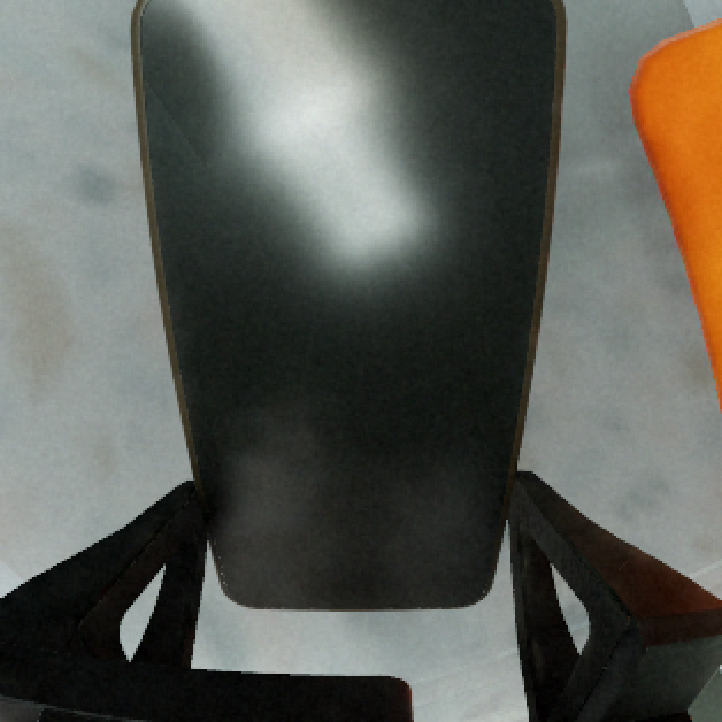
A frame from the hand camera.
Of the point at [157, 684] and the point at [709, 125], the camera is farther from the point at [709, 125].
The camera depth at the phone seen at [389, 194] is 102 mm.
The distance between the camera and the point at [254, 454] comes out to 129 mm.
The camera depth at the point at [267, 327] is 114 mm.
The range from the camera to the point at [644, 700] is 75 mm.
